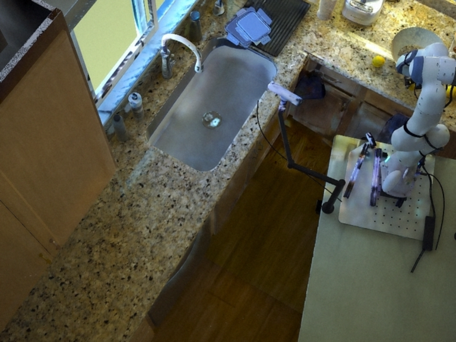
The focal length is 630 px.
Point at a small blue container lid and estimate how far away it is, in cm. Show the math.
Position in the image: (253, 24)
Edge pixels: (236, 23), (268, 26)
Apparent span = sqrt((268 - 236)^2 + (26 - 23)^2) = 32 px
Real span: about 17.6 cm
Distance from the camera = focal length * real span / apparent span = 630 * 17.6 / 32 = 346.5 cm
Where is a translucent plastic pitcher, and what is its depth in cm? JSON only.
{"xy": [323, 15], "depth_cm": 340.9}
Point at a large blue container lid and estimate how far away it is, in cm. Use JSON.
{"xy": [233, 34], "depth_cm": 336.9}
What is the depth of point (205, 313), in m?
3.729
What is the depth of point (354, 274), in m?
2.909
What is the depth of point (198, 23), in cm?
324.8
